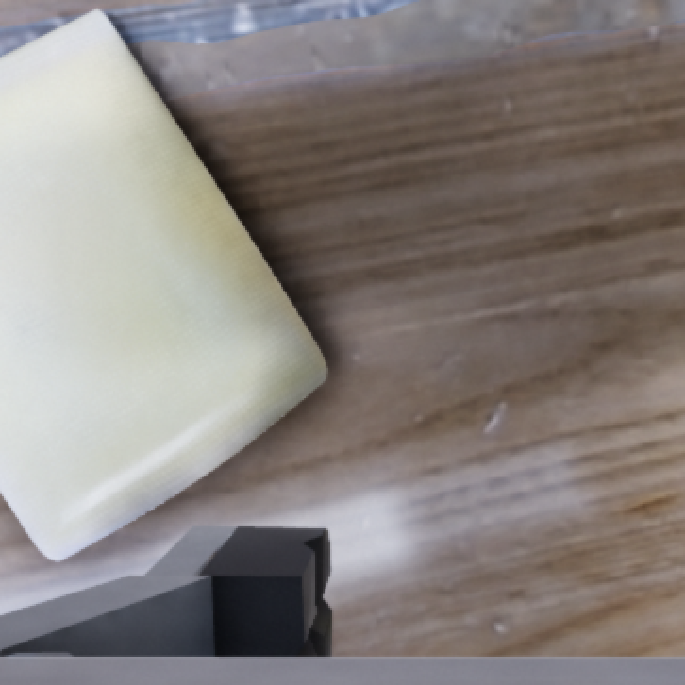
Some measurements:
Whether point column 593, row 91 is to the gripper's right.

Yes

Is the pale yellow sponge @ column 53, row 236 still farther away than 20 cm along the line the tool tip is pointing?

No

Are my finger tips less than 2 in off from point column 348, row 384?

No

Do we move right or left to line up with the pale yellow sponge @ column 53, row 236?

Hmm, left.

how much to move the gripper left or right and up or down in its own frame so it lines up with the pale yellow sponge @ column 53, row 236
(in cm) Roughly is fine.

Move the gripper 9 cm left and 4 cm up.

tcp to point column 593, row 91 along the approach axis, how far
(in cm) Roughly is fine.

That'd be 12 cm.

